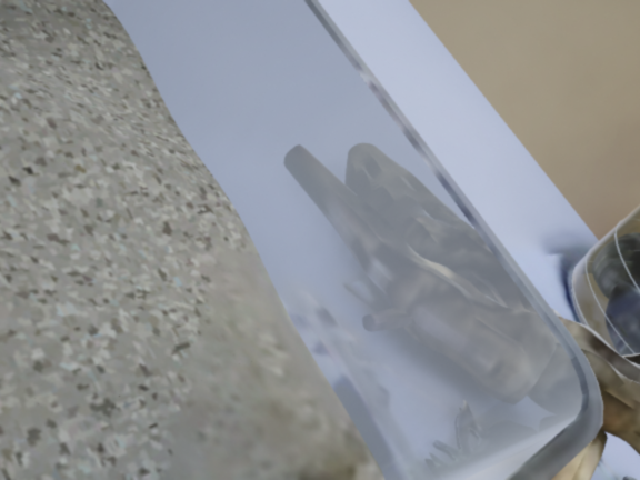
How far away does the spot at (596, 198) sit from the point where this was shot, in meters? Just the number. 0.443
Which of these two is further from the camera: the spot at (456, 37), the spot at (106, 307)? spot at (456, 37)
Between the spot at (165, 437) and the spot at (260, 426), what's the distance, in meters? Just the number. 0.022
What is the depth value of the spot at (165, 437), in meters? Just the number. 0.140
